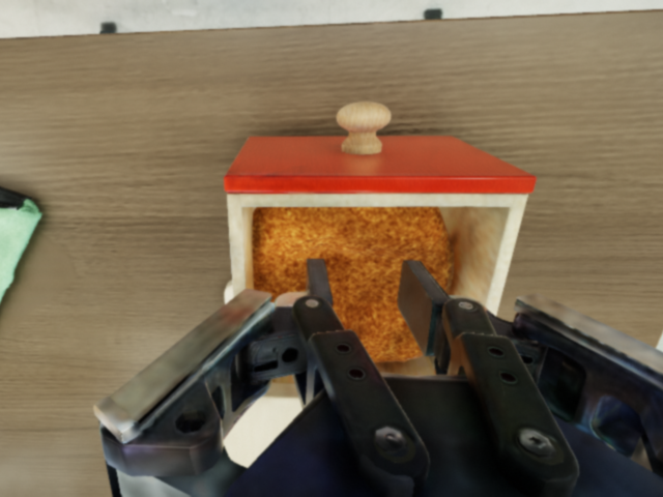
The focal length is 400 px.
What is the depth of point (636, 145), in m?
0.230
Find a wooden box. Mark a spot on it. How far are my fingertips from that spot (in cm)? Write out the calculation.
Where the fingertips would meet: at (361, 278), depth: about 17.0 cm
Wooden box: at (456, 176), depth: about 14.5 cm
Forward = object depth - fingertip depth = 14.5 - 17.0 = -2.5 cm
Right of the fingertips: about 2.9 cm
Down from the fingertips: about -3.9 cm
Straight-line distance = sqrt(forward^2 + right^2 + down^2) = sqrt((-2.5)^2 + 2.9^2 + (-3.9)^2) = 5.5 cm
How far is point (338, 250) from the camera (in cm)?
19.6
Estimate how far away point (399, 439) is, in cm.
6.9
